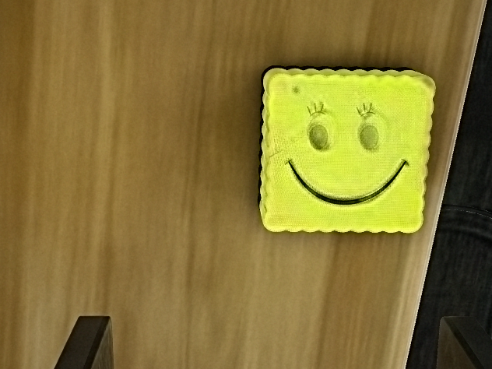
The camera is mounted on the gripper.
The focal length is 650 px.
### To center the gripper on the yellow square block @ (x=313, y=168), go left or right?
right

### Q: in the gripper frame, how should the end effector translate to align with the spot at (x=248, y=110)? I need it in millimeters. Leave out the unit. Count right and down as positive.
-4, -39

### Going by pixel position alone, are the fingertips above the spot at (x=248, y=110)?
no

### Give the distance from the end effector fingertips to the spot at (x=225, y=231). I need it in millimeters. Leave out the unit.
80

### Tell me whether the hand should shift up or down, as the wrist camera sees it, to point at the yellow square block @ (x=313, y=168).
up

